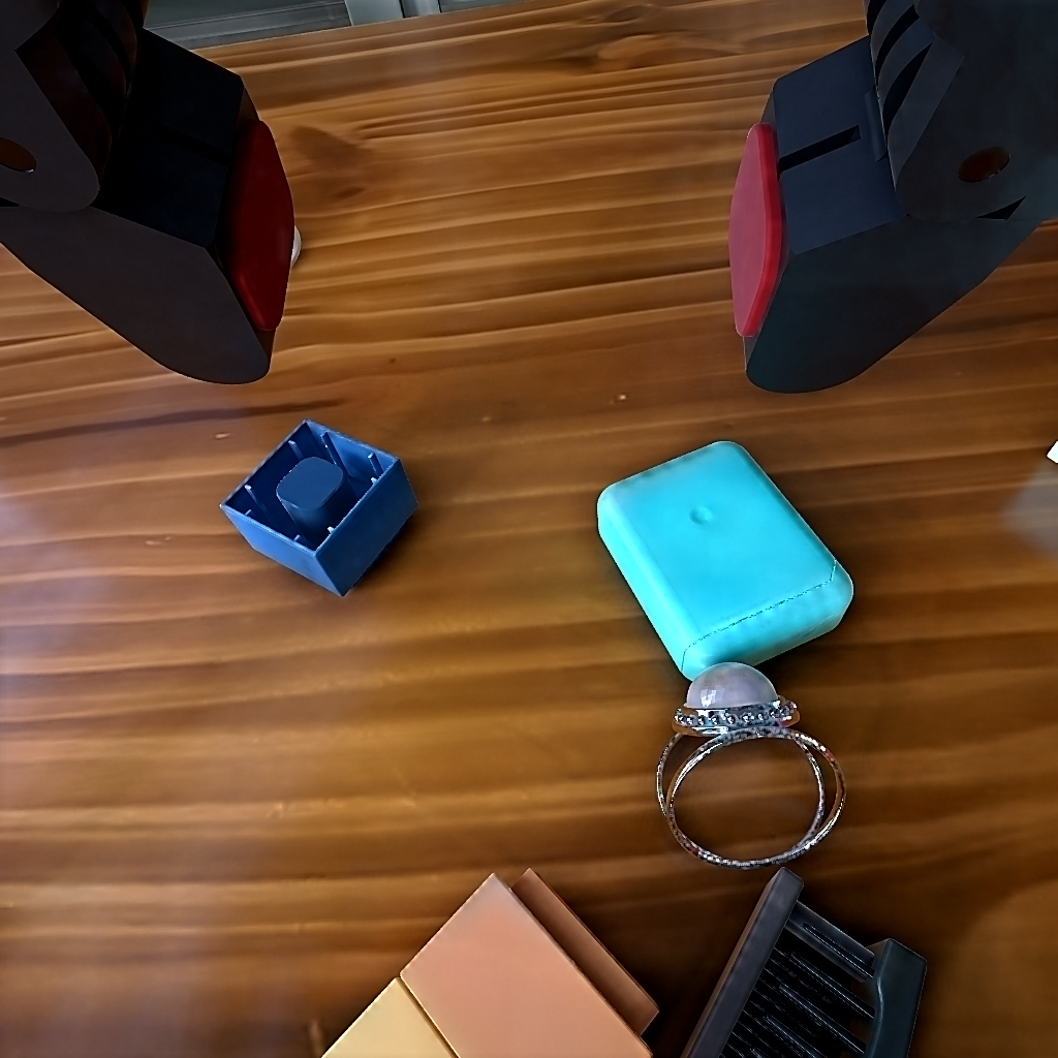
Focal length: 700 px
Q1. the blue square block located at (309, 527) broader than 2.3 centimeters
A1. Yep

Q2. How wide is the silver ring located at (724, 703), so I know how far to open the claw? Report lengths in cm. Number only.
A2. 2.9

